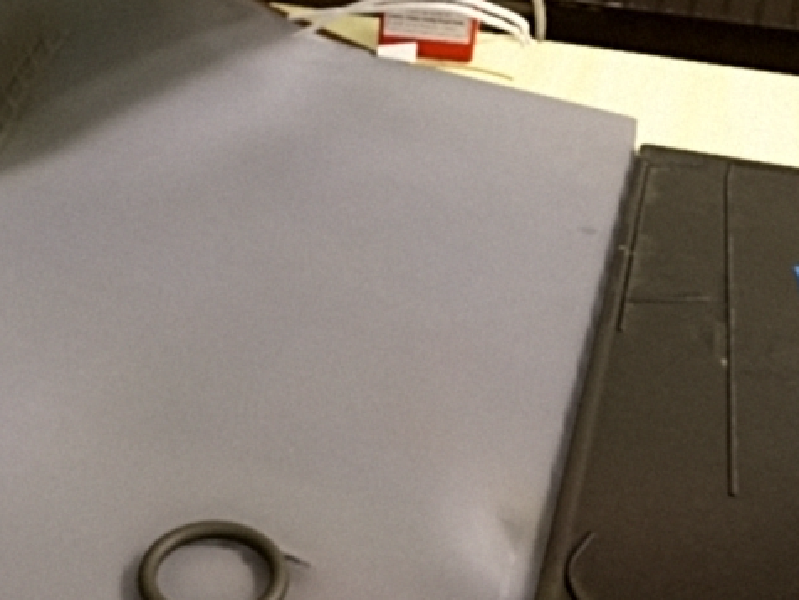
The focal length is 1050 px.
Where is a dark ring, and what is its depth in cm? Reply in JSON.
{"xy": [277, 563], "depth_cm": 26.4}
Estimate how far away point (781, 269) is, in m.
0.42
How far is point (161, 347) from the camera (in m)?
0.36
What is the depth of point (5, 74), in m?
0.48
